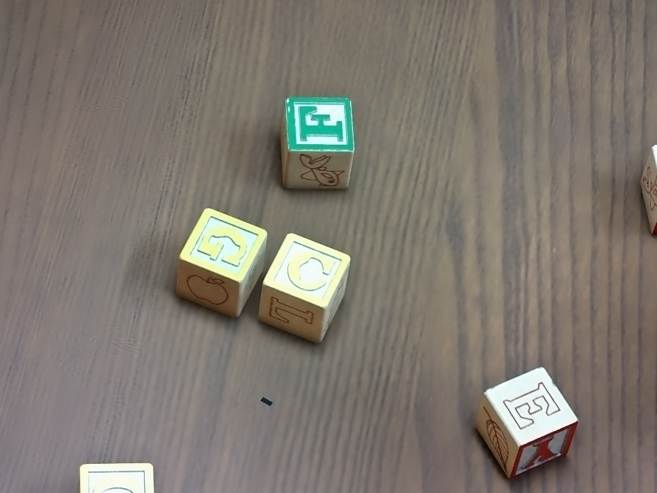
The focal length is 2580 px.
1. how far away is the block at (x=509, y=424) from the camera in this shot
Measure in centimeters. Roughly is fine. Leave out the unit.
108
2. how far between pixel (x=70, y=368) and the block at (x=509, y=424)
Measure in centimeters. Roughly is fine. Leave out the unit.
19
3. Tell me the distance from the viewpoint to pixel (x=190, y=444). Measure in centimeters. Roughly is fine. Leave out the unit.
110
